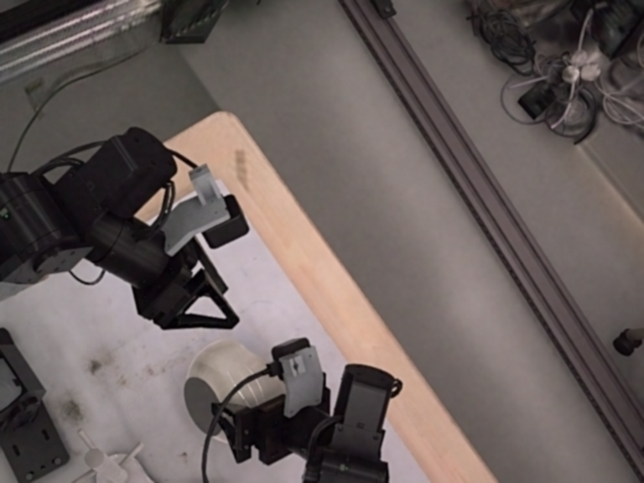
<question>Determine the distance from the white stand at (109, 474) to the surface at (2, 397).
[A] 13.9 in
[B] 9.0 in
[C] 5.8 in
[D] 3.7 in</question>
<answer>[C] 5.8 in</answer>
<question>What is the distance between the camera and the white stand at (109, 474)?
[A] 155.5 in
[B] 82.3 in
[C] 23.0 in
[D] 43.5 in</question>
<answer>[D] 43.5 in</answer>
<question>Which of the surface at (14, 372) or the surface at (178, 22) is the shorter distance from the camera?
[A] the surface at (14, 372)
[B] the surface at (178, 22)</question>
<answer>[A] the surface at (14, 372)</answer>
<question>What is the distance between the camera and the surface at (381, 9)?
[A] 129.1 in
[B] 84.6 in</question>
<answer>[B] 84.6 in</answer>
<question>Any idea how far the surface at (288, 369) is from the surface at (381, 9)?
[A] 29.0 in
[B] 9.9 in
[C] 49.7 in
[D] 17.0 in</question>
<answer>[C] 49.7 in</answer>
